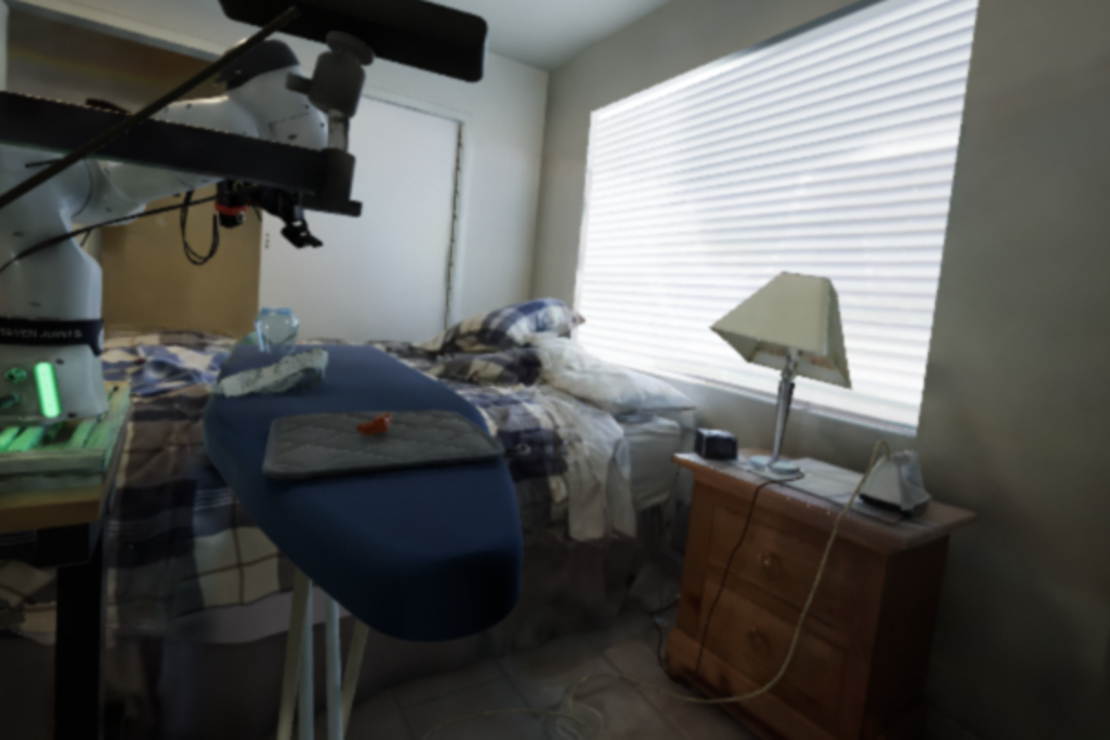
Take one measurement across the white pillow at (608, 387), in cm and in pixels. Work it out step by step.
Physical size ≈ 49.0 cm
Endpoints: (556, 370), (681, 411)
Size in the image = √((681 − 556)² + (411 − 370)²) = 132 px
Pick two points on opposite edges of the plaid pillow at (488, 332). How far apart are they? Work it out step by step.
Physical size ≈ 79.7 cm
Endpoints: (424, 349), (577, 311)
Size in the image = √((577 − 424)² + (349 − 311)²) = 158 px
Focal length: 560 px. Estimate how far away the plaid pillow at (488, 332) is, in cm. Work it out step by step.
Depth = focal length × physical size / size in the image = 560 × 79.7 / 158 = 282.5 cm
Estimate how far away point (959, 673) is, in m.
1.436
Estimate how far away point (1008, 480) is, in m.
1.363
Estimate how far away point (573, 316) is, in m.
2.909
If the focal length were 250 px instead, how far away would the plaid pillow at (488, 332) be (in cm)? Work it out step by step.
Depth = focal length × physical size / size in the image = 250 × 79.7 / 158 = 126.1 cm
